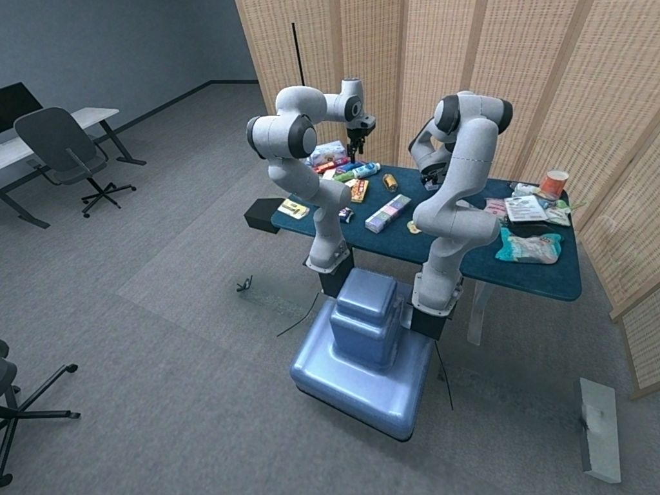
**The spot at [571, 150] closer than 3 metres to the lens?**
yes

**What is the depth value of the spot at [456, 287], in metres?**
1.05 metres

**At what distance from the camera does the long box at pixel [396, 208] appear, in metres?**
1.41 metres

